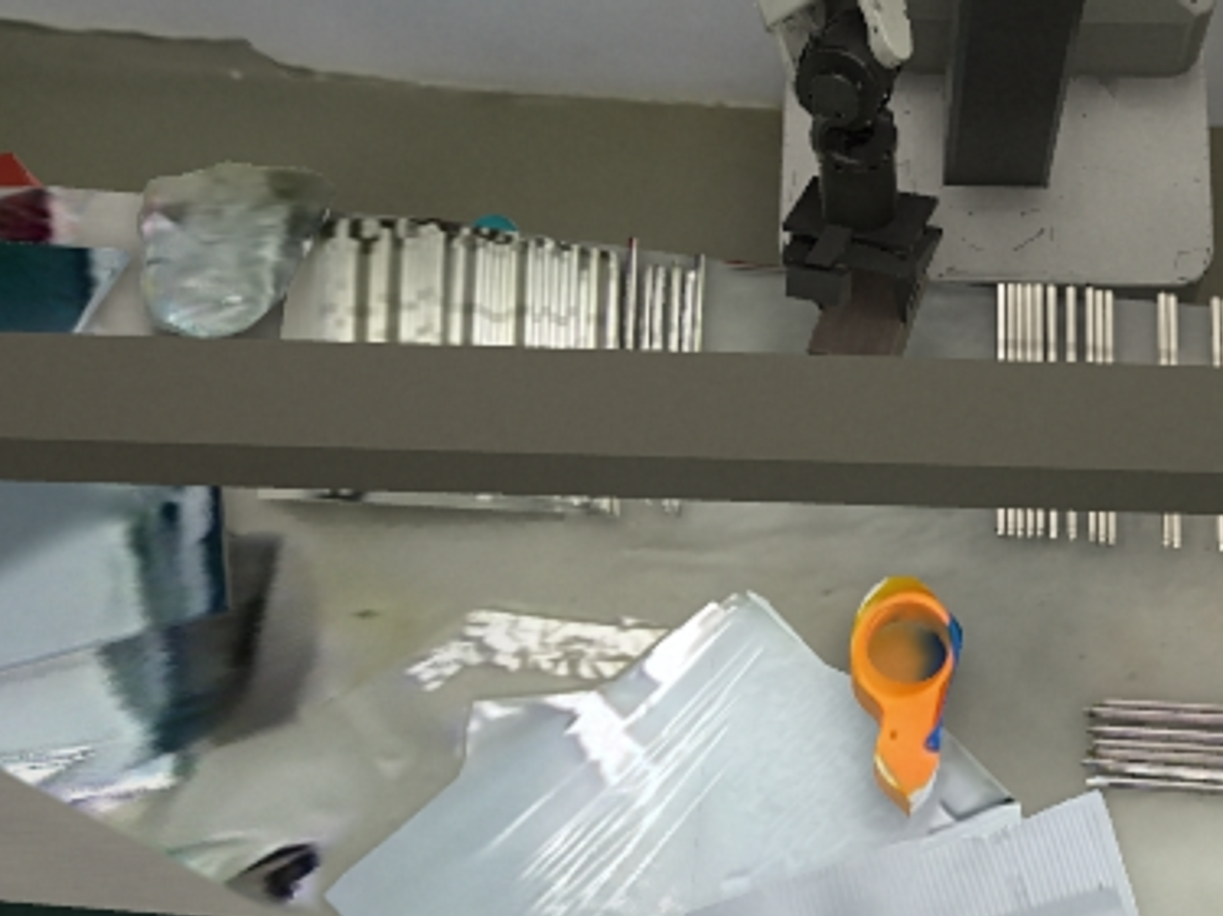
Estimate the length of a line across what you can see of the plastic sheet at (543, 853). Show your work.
Real size ≈ 24.2 cm
Opposite edges: (382, 842), (694, 865)
Size in pixels = √((694 - 382)² + (865 - 842)²) = 313 px
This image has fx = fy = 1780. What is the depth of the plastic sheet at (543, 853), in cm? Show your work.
Distance from the camera = focal length · real size / size in pixels = 1780 · 24.2 / 313 = 137.6 cm
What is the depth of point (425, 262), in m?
1.495
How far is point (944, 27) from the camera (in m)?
2.026
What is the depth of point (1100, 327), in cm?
149.8
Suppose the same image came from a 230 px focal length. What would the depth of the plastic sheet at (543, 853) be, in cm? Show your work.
Distance from the camera = focal length · real size / size in pixels = 230 · 24.2 / 313 = 17.8 cm
